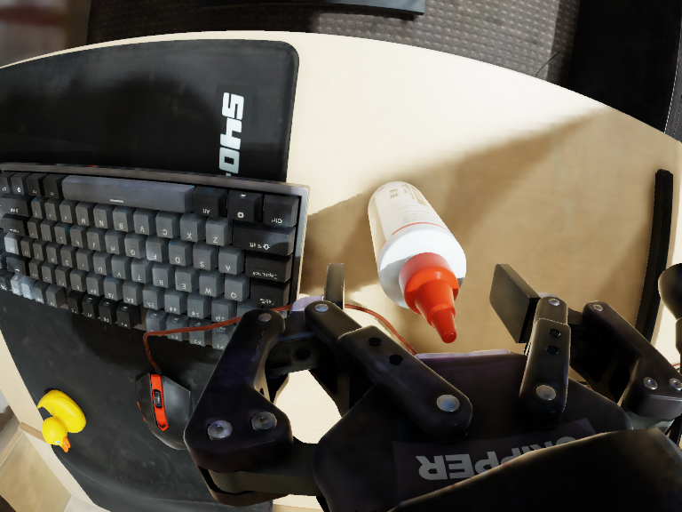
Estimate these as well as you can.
**Question:** How far are the gripper fingertips from the cable at pixel x=236, y=318 in cm?
**Answer:** approx. 12.3 cm

**Question:** Does the hand have to go higher or lower in its camera image to point at pixel x=238, y=35?
**Answer:** up

**Question:** With a tolerance of 5 cm, is the gripper pointed at the white glue bottle at pixel x=411, y=216?
**Answer:** yes

**Question:** If I want the fingers aimed exactly at pixel x=70, y=97, how do I shift them without going forward in cm?
**Answer:** left by 25.9 cm and up by 11.0 cm

**Question:** Should the jaws be shifted right to match up with pixel x=238, y=35?
**Answer:** no

**Question:** What planar nudge makes the fingers point straight at pixel x=669, y=172 in cm?
**Answer:** right by 25.1 cm and up by 5.8 cm

**Question:** Along the viewing direction, how far away is the white glue bottle at pixel x=411, y=216 in cm?
**Answer:** approx. 16.6 cm

